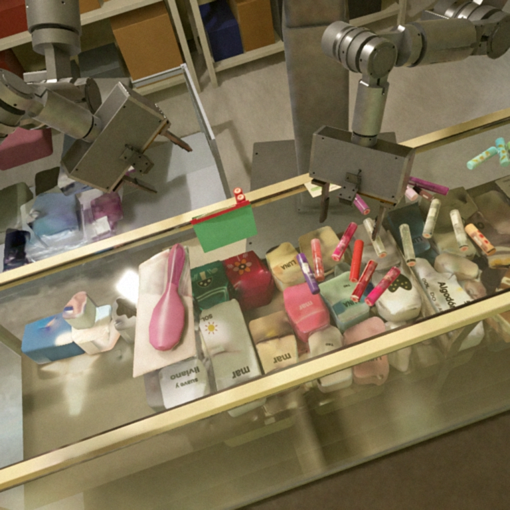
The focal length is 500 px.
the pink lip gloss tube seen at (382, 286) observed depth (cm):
86.8
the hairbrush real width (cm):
11.0
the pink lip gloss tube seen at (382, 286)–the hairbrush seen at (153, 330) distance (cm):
40.9
